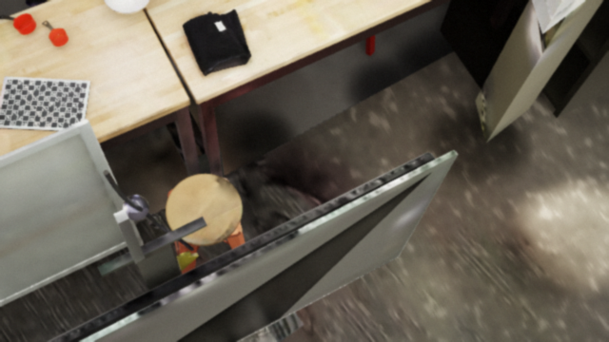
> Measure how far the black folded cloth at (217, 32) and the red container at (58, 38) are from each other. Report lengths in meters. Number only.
0.57
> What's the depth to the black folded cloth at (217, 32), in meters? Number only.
2.86
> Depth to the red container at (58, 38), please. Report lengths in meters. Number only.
2.86
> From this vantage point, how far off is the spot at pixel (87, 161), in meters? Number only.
2.51
